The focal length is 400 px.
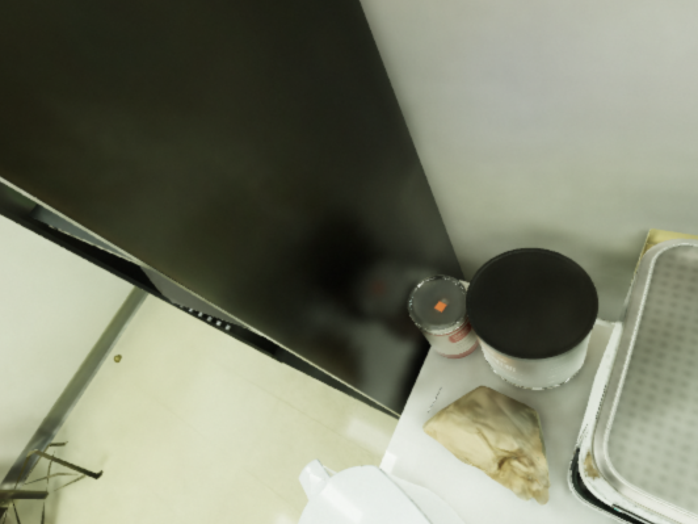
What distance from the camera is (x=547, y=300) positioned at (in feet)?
1.701

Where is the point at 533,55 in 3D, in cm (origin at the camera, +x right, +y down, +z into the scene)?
(16.5, -18.4, 37.0)

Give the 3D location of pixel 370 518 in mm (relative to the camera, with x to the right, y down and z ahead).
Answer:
(21, 250, 388)

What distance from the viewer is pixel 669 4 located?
0.291 metres

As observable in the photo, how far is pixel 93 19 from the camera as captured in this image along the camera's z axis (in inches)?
8.57

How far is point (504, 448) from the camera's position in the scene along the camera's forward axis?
549 mm

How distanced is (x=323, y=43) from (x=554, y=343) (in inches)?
16.48

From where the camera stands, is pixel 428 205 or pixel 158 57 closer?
pixel 158 57

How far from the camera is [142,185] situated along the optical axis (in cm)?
25.7

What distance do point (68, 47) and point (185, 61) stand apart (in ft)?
0.222

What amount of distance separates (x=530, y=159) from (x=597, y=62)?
14.2cm

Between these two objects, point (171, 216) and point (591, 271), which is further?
point (591, 271)

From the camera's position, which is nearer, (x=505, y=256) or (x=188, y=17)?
(x=188, y=17)

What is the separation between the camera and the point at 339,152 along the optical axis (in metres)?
0.412

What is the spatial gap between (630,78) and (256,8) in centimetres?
31.0

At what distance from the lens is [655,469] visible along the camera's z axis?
0.823ft

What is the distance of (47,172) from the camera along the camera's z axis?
0.705 ft
